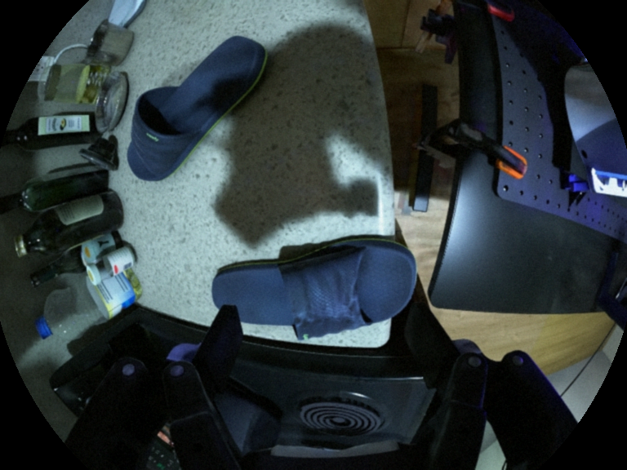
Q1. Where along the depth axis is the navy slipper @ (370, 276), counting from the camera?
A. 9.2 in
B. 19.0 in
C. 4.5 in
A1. A

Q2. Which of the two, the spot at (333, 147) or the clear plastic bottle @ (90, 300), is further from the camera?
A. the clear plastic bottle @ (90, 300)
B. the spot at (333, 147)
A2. A

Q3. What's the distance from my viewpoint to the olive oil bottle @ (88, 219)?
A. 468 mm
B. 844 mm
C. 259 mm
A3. C

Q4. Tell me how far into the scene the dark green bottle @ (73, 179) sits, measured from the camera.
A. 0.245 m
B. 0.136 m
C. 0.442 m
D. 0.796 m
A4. A

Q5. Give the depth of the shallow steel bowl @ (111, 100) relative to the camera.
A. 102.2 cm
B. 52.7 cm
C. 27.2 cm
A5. C

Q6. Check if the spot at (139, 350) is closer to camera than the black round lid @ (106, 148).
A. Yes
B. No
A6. B

